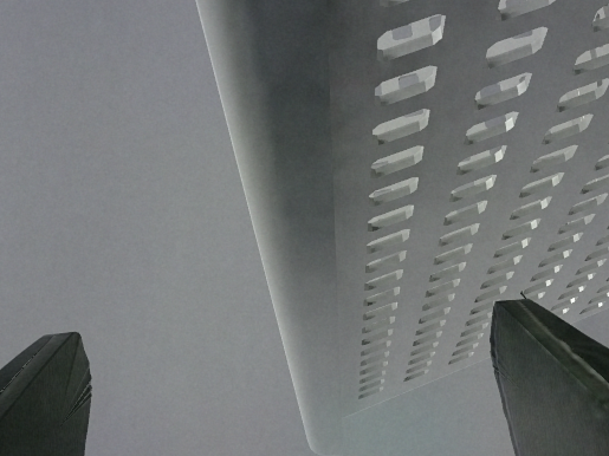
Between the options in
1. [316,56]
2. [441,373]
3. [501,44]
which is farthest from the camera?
[501,44]

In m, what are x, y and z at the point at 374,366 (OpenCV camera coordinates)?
(0.018, 0.036, 0.258)

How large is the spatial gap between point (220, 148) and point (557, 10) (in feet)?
1.318

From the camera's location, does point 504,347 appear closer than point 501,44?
Yes

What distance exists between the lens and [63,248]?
48.9cm

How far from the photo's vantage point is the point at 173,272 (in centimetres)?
48.4

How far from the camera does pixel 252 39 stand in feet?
0.262

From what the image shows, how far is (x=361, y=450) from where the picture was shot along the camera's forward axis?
454 mm

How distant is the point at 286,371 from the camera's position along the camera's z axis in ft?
1.533

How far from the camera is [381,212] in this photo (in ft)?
0.497

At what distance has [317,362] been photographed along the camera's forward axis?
0.185m

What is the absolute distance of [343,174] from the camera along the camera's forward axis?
13.3 centimetres

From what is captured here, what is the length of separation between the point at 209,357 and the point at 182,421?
3.2 cm

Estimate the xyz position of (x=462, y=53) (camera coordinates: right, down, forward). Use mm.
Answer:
(18, -20, 114)

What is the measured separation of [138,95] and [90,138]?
0.034m

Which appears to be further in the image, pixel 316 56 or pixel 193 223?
pixel 193 223

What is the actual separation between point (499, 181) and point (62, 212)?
1.212 feet

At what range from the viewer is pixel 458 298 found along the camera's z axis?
219 mm

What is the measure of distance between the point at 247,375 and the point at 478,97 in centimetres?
18.7

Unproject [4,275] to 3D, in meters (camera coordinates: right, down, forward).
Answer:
(-0.145, 0.023, 0.484)

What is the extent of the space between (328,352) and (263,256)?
4.8cm

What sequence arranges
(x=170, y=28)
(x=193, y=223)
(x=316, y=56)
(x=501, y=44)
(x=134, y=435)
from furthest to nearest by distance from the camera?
(x=170, y=28), (x=193, y=223), (x=134, y=435), (x=501, y=44), (x=316, y=56)

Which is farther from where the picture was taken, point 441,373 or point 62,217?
point 62,217
